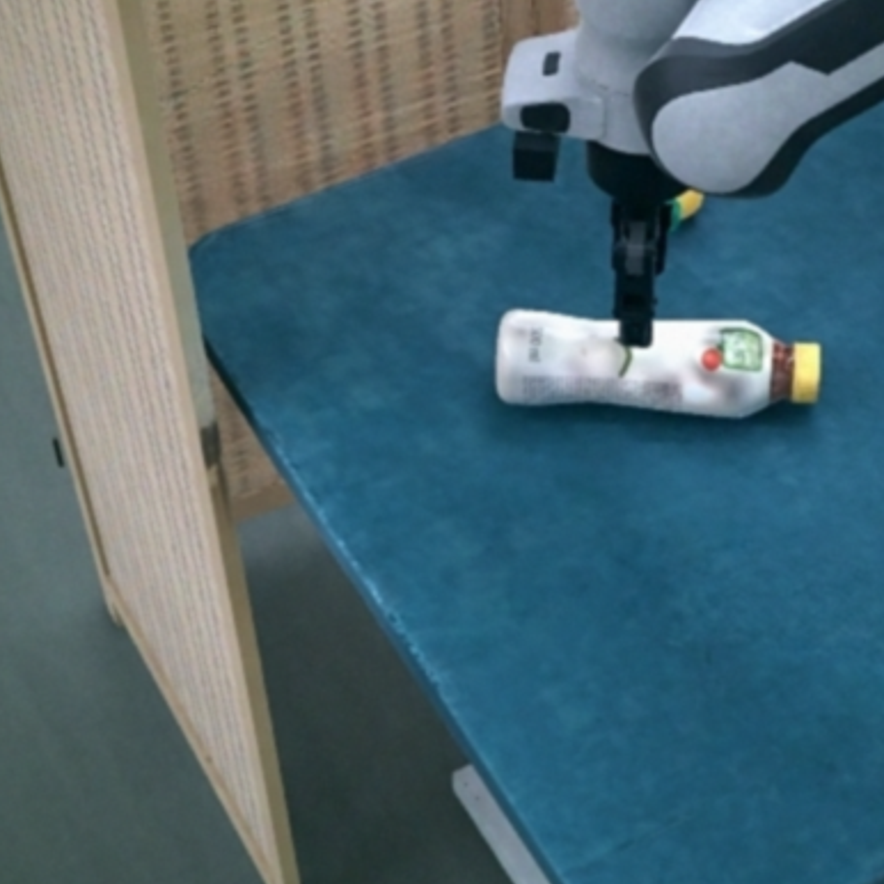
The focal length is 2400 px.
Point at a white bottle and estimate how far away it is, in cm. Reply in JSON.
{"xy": [582, 372], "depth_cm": 163.9}
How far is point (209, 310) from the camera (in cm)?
173.8
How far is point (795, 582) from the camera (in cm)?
158.2
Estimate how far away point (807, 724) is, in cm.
150.7
